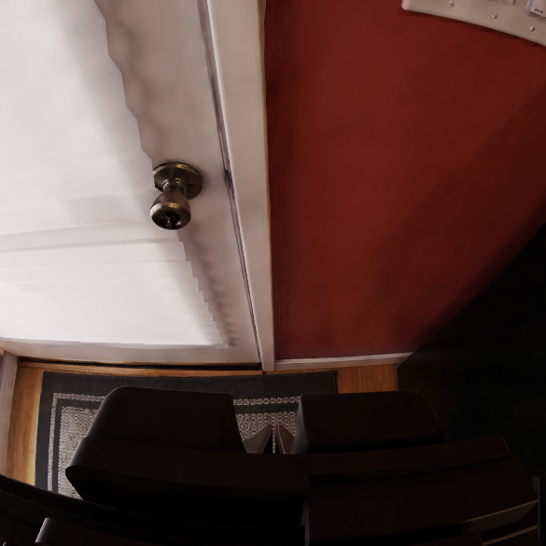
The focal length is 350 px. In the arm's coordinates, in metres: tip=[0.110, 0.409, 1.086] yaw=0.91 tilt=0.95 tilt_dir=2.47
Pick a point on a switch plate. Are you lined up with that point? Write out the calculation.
Switch plate: pixel (480, 13)
Going straight down, the gripper lands at: (275, 447)
Gap right in the image ~ 0.175 m
Gap up in the image ~ 0.284 m
Image right, in the arm's axes = (cos(yaw), sin(yaw)) = (cos(0.91), sin(0.91)) = (0.614, 0.790)
Image up, in the arm's axes = (-sin(yaw), cos(yaw)) = (-0.790, 0.614)
Move = gap right * image right + gap up * image up = 0.175 * (0.614, 0.790) + 0.284 * (-0.790, 0.614) = (-0.117, 0.313) m
Goal = tip + move = (0.110, 0.409) + (-0.117, 0.313) = (-0.007, 0.722) m
Distance to move = sqrt((-0.117)**2 + 0.313**2) = 0.334 m
Lined up (within 0.02 m)? 0.334 >= 0.02, so no
